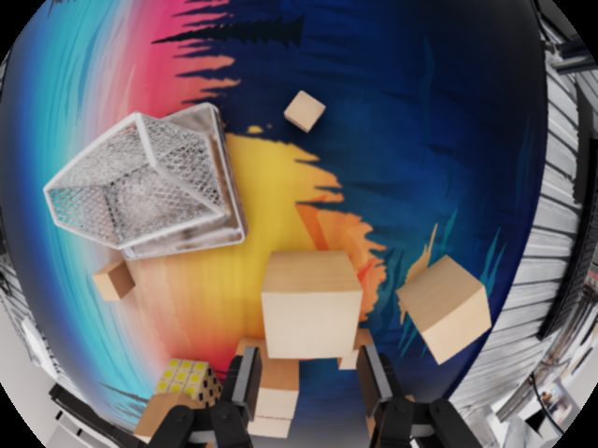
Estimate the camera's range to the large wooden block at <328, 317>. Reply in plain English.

Around 134 mm.

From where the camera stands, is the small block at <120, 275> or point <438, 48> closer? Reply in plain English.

Should be point <438, 48>.

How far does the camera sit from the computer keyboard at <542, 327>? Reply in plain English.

Approximately 235 mm.

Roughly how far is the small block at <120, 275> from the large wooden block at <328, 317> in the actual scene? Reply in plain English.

I'd say 197 mm.

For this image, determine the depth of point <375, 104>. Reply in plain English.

150 mm, roughly.

